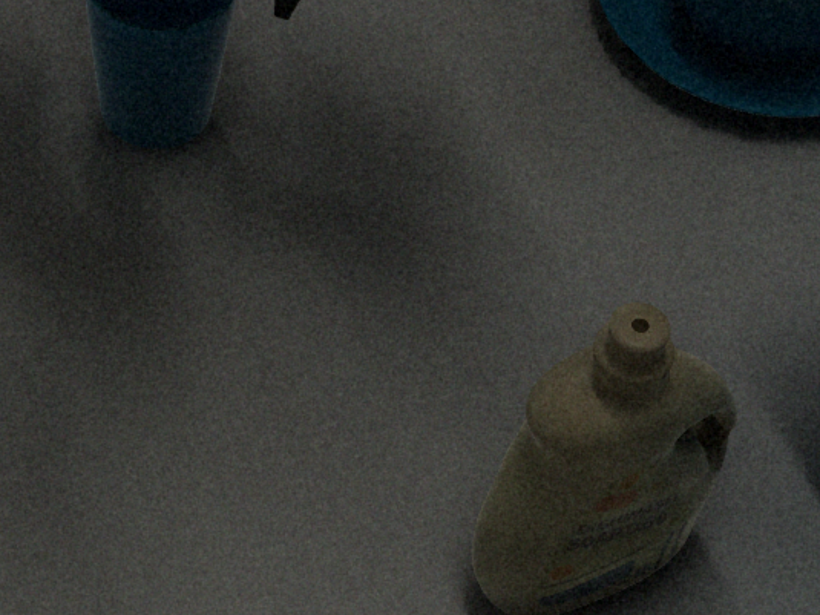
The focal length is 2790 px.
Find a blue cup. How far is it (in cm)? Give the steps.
Location: (166, 101)
Opposite edges: (90, 34), (228, 34)
Size in pixels = 228 - 90 = 138 px
True size ≈ 3.6 cm
Distance = focal length · true size / size in pixels = 2790 · 3.6 / 138 = 72.8 cm
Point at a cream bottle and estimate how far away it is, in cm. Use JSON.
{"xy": [549, 539], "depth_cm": 64.3}
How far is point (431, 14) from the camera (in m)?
0.80
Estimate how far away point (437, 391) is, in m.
0.71
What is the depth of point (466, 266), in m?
0.74
